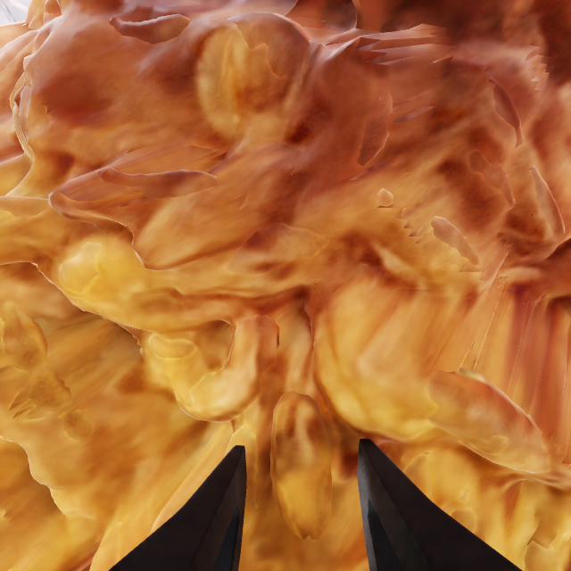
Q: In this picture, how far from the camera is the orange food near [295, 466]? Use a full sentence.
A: Seen from the camera, the orange food near [295, 466] lies at a depth of 10.2 cm.
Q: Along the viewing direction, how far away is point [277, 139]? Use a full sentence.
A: Relative to the camera, point [277, 139] sits at a depth of 12.0 cm.
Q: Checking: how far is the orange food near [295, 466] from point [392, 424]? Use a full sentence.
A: The orange food near [295, 466] and point [392, 424] sit about 2.9 cm from each other.
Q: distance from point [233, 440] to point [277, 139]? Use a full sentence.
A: The vector from point [233, 440] to point [277, 139] has a length of 9.7 cm.
